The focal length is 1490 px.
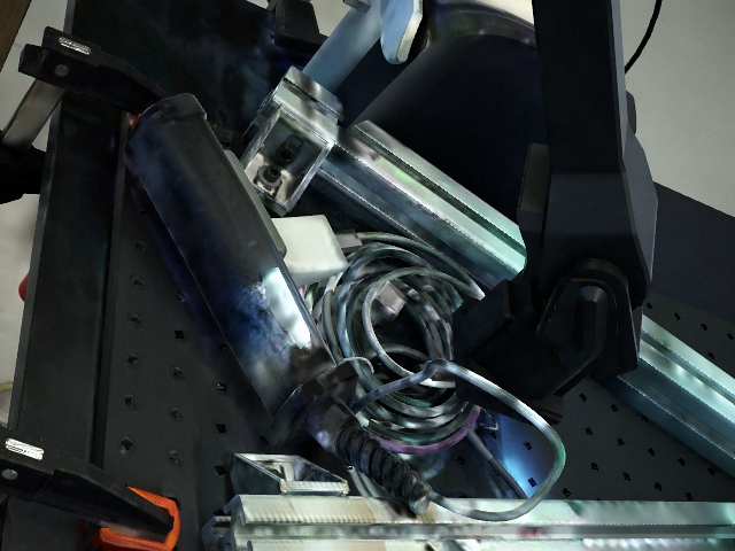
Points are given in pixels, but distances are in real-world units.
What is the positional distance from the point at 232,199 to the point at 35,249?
10.9cm

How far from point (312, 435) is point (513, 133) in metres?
0.282

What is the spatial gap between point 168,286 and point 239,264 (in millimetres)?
51

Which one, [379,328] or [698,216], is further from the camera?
[698,216]

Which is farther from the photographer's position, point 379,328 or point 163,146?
point 379,328

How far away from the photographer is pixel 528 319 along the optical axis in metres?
0.784

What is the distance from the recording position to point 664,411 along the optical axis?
95.0 centimetres

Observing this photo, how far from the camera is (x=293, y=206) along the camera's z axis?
0.875m

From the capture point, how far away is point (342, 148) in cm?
88.4

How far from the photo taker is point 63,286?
77.7cm

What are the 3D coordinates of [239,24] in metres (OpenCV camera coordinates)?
(-0.084, -0.166, 0.983)

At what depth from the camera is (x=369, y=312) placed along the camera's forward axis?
838 millimetres

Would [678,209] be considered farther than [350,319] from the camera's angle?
Yes

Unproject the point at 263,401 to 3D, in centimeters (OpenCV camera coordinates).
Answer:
(-5.3, 6.4, 76.4)

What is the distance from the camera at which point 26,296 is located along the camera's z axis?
0.776 meters

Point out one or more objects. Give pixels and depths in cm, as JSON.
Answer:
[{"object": "black rounded cylinder", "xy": [286, 355], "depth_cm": 75.6}]

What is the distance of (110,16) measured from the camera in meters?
0.918

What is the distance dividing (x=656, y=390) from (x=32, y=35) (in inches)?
48.56
